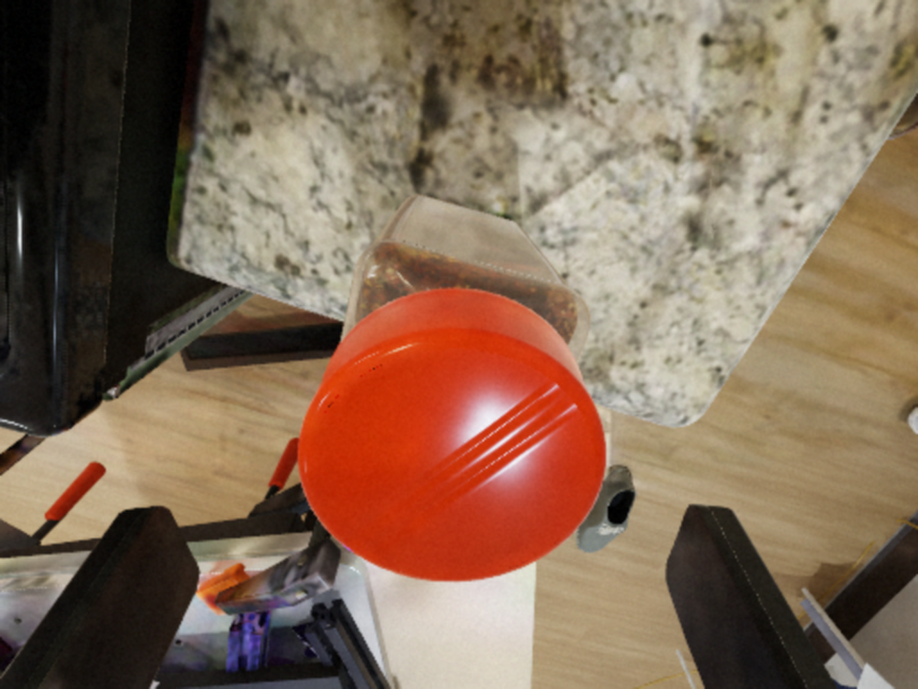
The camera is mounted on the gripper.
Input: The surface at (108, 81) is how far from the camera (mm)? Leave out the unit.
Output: 148
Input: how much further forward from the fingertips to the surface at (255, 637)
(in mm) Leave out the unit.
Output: 113
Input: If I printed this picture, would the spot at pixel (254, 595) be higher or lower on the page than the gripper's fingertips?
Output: lower
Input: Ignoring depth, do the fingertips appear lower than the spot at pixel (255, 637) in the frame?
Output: nope
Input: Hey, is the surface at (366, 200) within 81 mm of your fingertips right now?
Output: nope
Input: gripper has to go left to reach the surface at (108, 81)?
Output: yep
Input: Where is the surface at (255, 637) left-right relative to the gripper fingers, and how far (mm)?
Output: left: 148
